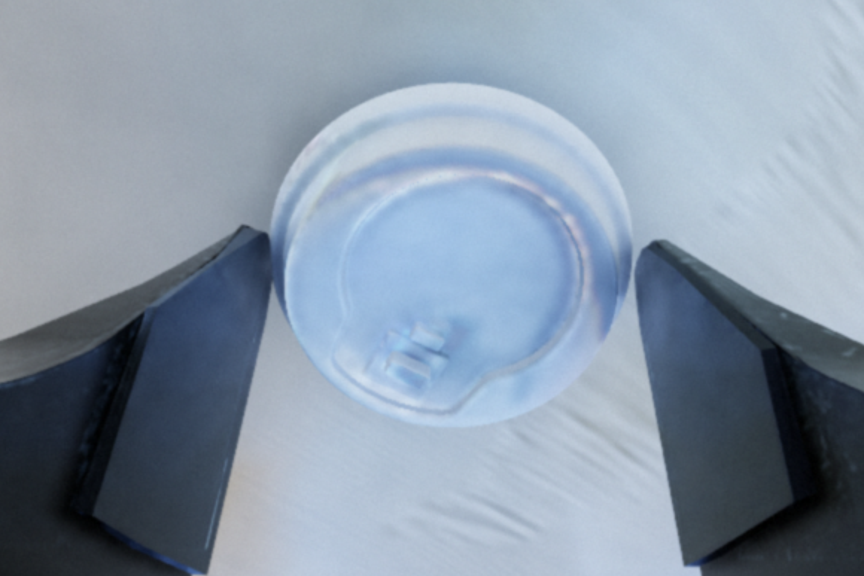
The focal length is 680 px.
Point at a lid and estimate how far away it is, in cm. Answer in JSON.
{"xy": [401, 225], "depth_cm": 13.2}
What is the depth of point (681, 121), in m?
0.166
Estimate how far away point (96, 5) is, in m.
0.154
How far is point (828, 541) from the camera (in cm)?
8.0
